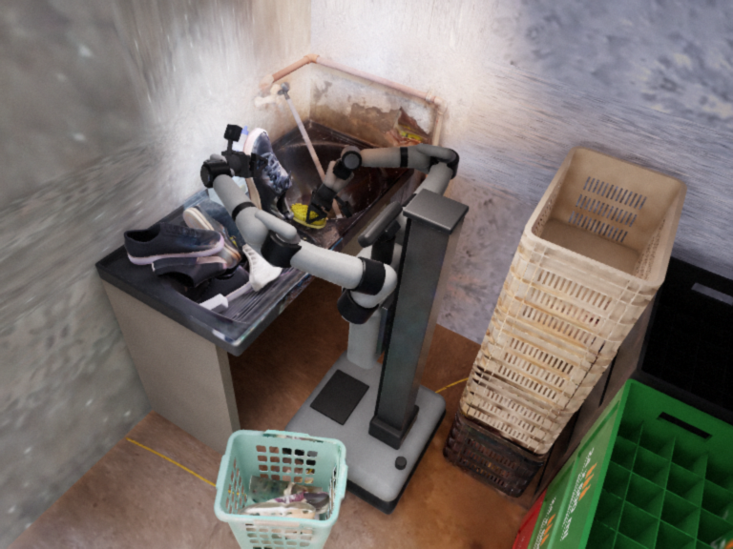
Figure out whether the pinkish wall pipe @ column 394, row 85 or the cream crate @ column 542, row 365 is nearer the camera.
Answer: the cream crate
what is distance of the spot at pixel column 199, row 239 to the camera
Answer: 1.65 meters
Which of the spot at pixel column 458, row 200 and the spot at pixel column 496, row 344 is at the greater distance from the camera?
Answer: the spot at pixel column 458, row 200
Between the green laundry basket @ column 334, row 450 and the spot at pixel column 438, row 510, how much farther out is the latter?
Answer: 0.27 meters
